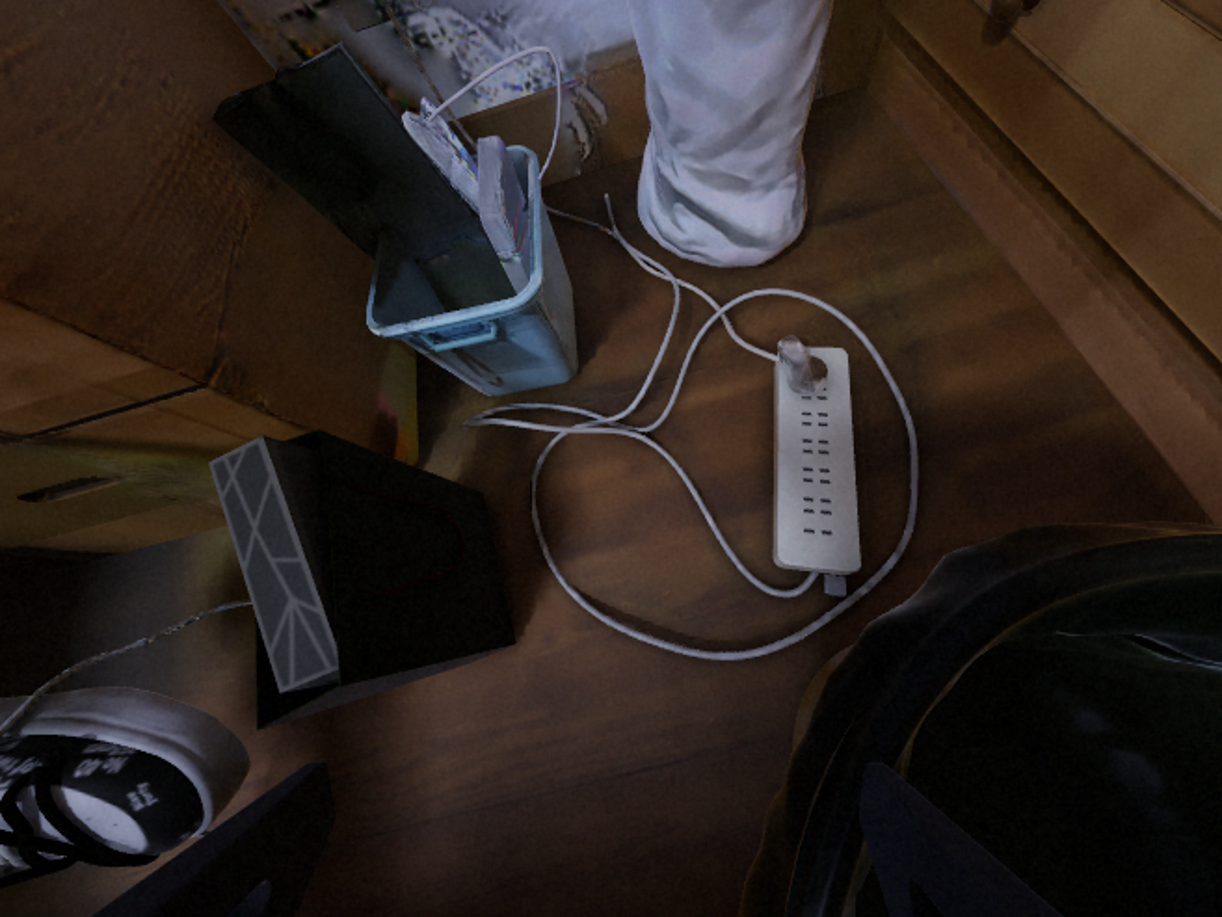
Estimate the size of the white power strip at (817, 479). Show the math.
Physical size ≈ 21.0 cm
Edges: (817, 348), (817, 571)
Size in the image = 571 - 348 = 223 px
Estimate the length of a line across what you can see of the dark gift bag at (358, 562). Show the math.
Physical size ≈ 16.2 cm
Edges: (330, 433), (387, 689)
Size in the image = sqrt((387 - 330)^2 + (689 - 433)^2) = 262 px
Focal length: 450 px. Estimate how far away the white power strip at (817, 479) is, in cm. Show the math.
Distance from the camera = focal length * physical size / size in the image = 450 * 21.0 / 223 = 42.4 cm
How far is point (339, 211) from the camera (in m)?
0.405
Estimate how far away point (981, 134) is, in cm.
44.9
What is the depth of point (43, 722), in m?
0.248
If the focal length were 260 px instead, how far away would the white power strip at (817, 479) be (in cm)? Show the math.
Distance from the camera = focal length * physical size / size in the image = 260 * 21.0 / 223 = 24.5 cm
